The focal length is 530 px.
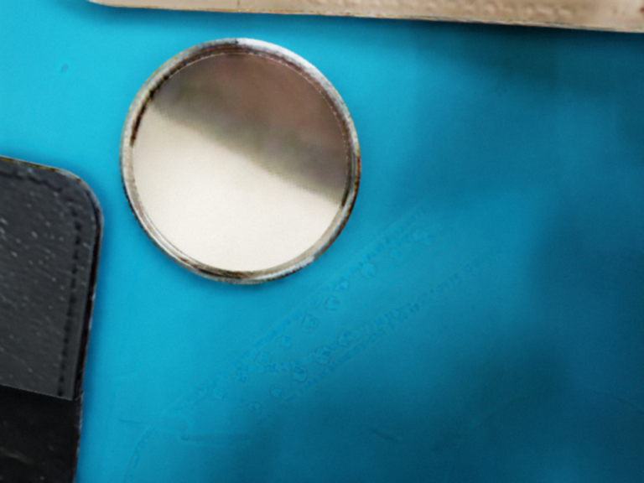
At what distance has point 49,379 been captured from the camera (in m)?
0.113

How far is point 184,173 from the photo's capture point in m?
0.107

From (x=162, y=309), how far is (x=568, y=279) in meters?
0.085

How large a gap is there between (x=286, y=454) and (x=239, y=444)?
1.1 centimetres

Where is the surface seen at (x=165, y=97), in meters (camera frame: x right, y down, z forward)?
(-0.030, -0.028, 0.103)

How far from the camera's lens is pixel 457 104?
10.2 cm

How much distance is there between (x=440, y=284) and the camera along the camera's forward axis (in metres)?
0.109

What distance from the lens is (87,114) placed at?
0.106 meters

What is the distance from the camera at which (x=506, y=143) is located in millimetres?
103

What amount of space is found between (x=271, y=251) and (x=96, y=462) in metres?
0.066

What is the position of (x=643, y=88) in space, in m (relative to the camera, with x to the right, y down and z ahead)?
(0.060, -0.028, 0.099)

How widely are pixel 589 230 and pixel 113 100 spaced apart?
0.320 feet

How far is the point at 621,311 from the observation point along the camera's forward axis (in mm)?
108

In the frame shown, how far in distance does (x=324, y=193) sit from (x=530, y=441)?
0.230 feet

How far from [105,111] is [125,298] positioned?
39 mm

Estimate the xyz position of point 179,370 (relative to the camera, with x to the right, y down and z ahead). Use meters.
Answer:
(-0.031, 0.028, 0.117)

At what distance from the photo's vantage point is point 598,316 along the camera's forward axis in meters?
0.109

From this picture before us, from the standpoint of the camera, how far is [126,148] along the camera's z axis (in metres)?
0.105
